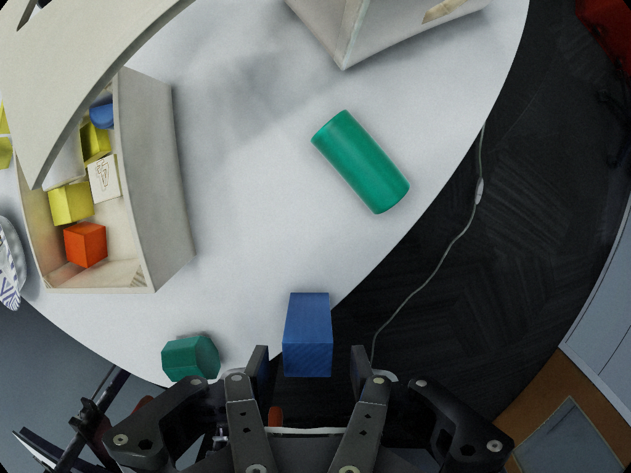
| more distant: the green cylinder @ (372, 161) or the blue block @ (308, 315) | blue block |
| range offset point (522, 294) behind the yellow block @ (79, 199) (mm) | 843 |
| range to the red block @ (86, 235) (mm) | 156 |
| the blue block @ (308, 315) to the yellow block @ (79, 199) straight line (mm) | 206 |
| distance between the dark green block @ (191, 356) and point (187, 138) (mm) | 166 |
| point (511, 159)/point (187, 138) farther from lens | point (511, 159) |
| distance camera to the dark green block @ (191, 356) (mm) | 183 |
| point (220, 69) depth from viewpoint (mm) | 151 |
